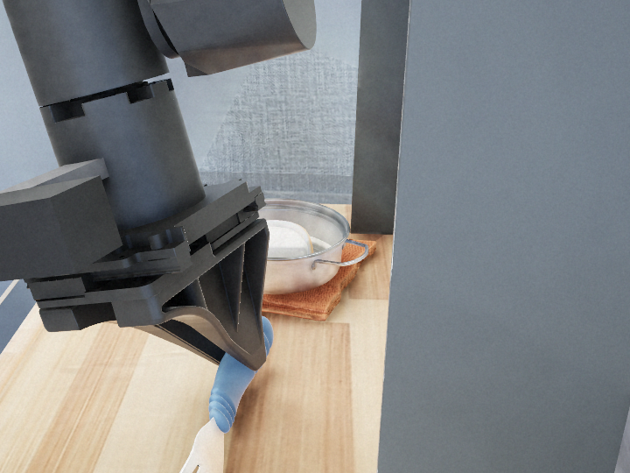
[request] Out of point <292, 378> and point <171, 103>, which is closer in?
A) point <171, 103> B) point <292, 378>
[reply] A)
[request] What is the depth value of the fork at <206, 451>?
A) 13.7 in B) 25.6 in
[reply] A)
[request] How far do you reckon point <123, 130> is from the fork at <206, 451>?
A) 5.7 in B) 11.6 in C) 23.6 in
[reply] A)
[request] Please report the distance between the lens and point <123, 130>.
A) 12.5 in B) 5.7 in
[reply] A)
[request] Looking at this photo, what's the depth of point <357, 240>?
A) 218.0 in B) 102.9 in C) 48.5 in D) 22.9 in
[reply] D)
[request] How far away from the viewer does point <103, 352> sit?
A) 17.8 in B) 38.1 in C) 26.0 in D) 55.7 in
[reply] A)
[request] Range to point <169, 182>?
A) 20.2 in B) 12.9 in C) 31.5 in
[reply] B)
[request] What distance separates point <66, 124> from the camera?
A) 12.5 in B) 7.2 in
[reply] A)
